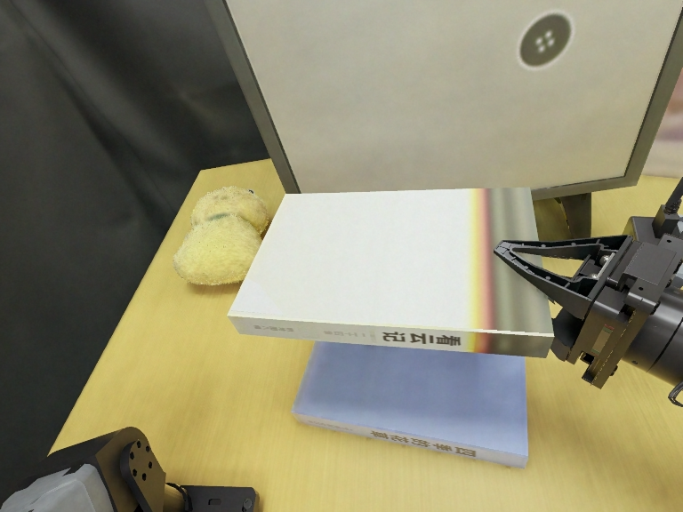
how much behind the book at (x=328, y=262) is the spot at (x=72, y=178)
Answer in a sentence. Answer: It's 0.525 m deeper.
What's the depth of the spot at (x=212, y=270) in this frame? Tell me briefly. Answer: Roughly 0.595 m from the viewpoint.
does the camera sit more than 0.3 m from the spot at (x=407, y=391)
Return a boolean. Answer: True
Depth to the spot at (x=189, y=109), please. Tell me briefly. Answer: Depth: 0.961 m.
